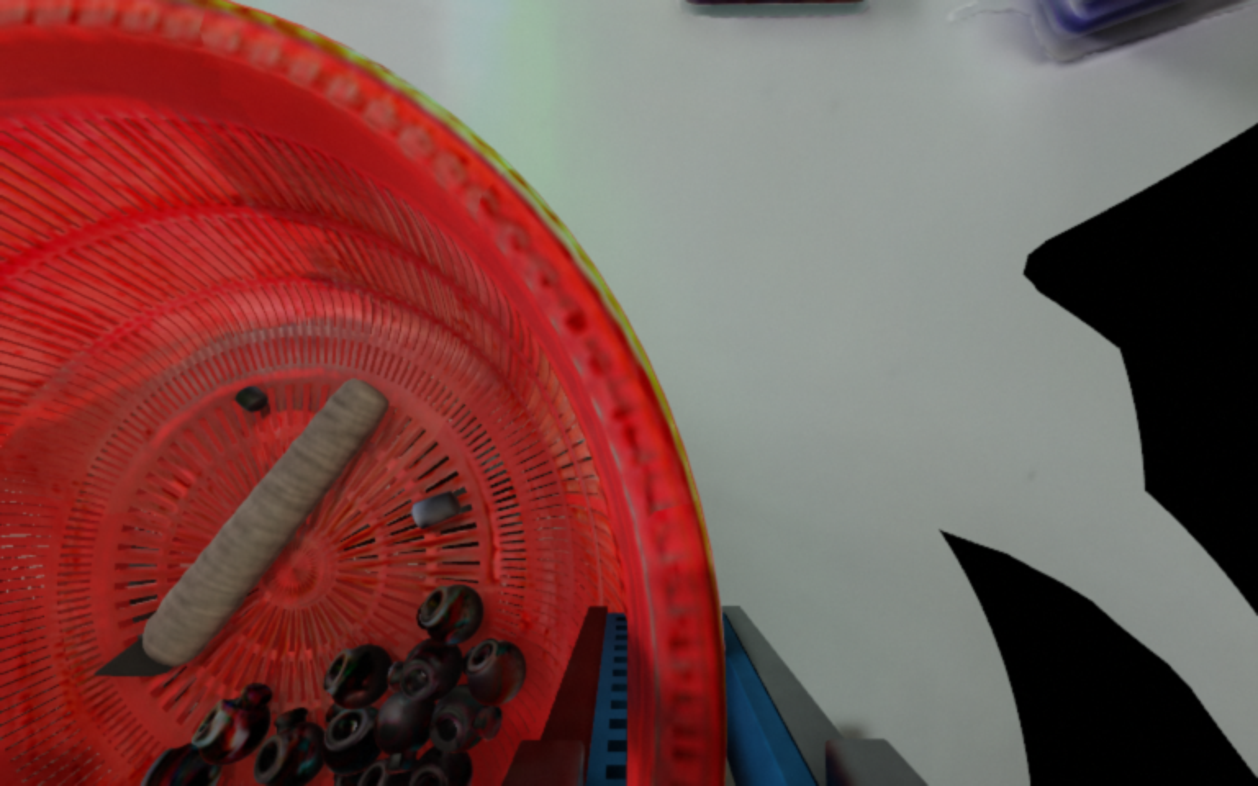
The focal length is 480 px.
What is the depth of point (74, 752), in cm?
14.5
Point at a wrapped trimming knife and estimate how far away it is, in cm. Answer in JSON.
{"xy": [315, 454], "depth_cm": 14.3}
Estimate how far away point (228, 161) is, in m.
0.113
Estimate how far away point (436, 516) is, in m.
0.145
